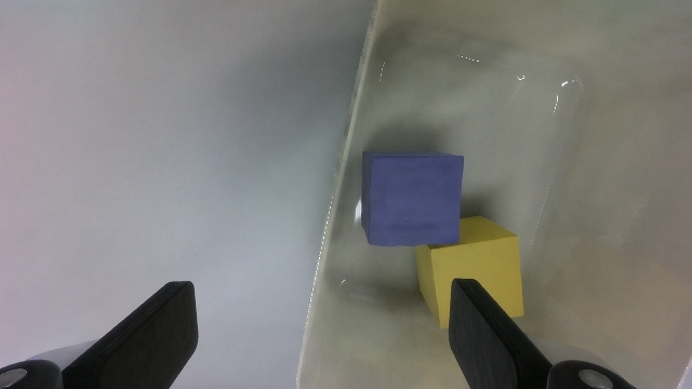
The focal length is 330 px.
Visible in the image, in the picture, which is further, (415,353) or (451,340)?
(415,353)

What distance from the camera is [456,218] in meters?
0.222

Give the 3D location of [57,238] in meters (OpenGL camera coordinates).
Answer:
(-0.245, -0.037, -0.283)

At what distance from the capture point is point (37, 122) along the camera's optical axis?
0.871ft

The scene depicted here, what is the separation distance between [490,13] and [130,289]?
353 millimetres

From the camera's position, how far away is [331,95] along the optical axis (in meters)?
0.267

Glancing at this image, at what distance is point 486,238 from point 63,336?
0.371m

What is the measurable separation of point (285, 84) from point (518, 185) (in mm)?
210

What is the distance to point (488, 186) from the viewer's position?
27.9 cm

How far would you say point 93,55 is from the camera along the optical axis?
258 millimetres

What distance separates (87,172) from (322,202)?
19.5cm

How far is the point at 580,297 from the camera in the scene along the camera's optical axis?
0.230m

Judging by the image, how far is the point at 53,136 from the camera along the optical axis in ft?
0.878

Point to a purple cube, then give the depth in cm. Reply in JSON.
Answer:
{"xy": [427, 202], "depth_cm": 21.9}

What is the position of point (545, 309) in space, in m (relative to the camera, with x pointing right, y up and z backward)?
(0.155, -0.089, -0.258)

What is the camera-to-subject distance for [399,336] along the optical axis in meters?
0.248

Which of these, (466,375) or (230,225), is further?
(230,225)

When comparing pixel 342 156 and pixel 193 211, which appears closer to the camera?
pixel 342 156
